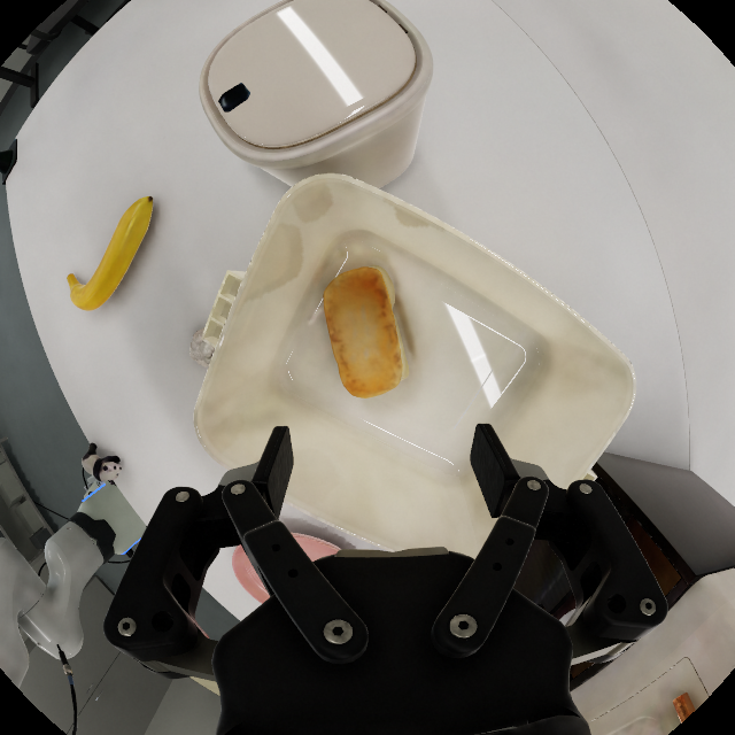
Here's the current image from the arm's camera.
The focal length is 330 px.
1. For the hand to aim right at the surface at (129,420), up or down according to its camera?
down
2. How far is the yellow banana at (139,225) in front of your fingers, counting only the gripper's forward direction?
177 mm
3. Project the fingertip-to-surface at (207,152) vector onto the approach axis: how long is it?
206 mm
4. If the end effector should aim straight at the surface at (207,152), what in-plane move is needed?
left by 176 mm / up by 191 mm
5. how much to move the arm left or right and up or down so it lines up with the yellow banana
left by 249 mm / up by 120 mm
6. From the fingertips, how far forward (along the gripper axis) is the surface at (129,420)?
172 mm
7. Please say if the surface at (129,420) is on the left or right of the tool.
left
